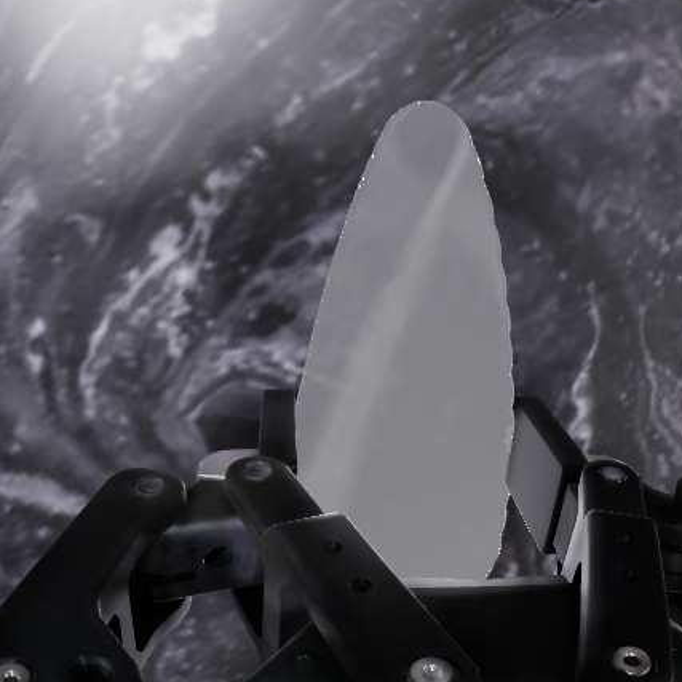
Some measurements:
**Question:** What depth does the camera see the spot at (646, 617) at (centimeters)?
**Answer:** ~8.3 cm

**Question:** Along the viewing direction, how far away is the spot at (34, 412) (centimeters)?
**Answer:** ~16.3 cm

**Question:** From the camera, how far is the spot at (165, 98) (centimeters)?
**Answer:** ~14.2 cm

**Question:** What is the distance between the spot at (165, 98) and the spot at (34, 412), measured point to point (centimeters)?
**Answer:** ~8.2 cm

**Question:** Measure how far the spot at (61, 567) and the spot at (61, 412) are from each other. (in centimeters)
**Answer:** ~7.9 cm

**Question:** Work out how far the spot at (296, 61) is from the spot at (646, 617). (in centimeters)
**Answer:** ~12.2 cm

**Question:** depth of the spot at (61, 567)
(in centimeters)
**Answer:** ~9.1 cm

